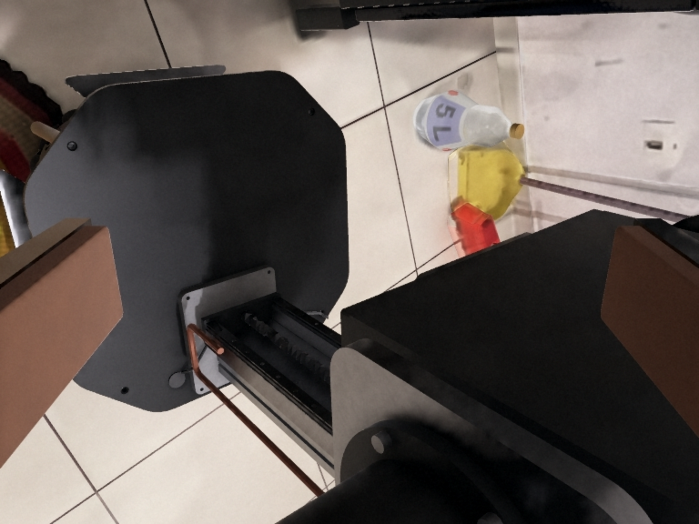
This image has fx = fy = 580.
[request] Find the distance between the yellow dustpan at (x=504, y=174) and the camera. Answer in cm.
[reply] Approximately 180.9 cm.
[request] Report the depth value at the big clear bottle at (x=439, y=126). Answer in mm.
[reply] Looks like 1449 mm.
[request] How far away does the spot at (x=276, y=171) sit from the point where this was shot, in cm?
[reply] It's about 95.3 cm away.
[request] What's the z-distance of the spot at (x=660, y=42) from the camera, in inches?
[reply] The depth is 52.5 in.
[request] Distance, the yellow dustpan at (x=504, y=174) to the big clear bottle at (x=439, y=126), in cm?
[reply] Roughly 44.9 cm in a straight line.
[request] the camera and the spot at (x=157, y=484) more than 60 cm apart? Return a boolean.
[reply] true
